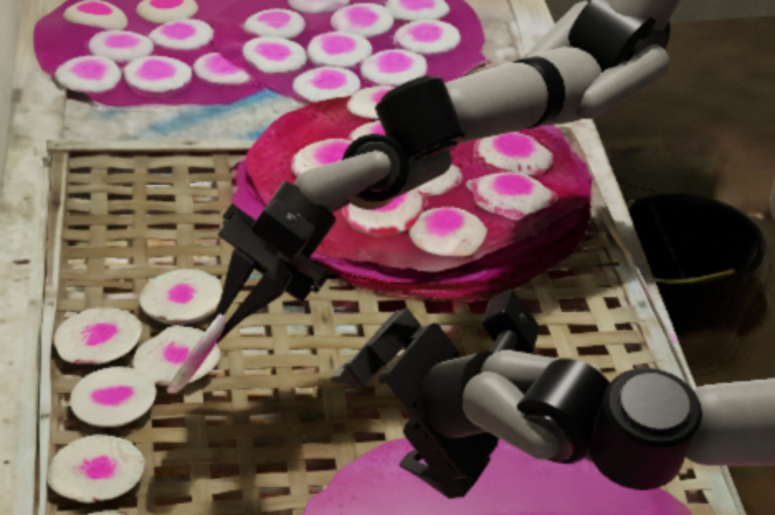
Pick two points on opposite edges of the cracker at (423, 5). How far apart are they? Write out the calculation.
Real size ≈ 7.8 cm
Endpoints: (389, 9), (446, 3)
Size in pixels = sqrt((446 - 389)^2 + (9 - 3)^2) = 57 px
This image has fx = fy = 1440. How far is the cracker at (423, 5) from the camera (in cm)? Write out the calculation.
Distance = focal length * real size / size in pixels = 1440 * 7.8 / 57 = 197.1 cm
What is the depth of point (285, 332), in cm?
142.2
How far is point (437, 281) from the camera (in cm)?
147.4
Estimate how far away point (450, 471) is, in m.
1.074
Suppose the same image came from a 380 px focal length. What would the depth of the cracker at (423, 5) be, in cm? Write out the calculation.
Distance = focal length * real size / size in pixels = 380 * 7.8 / 57 = 52.0 cm
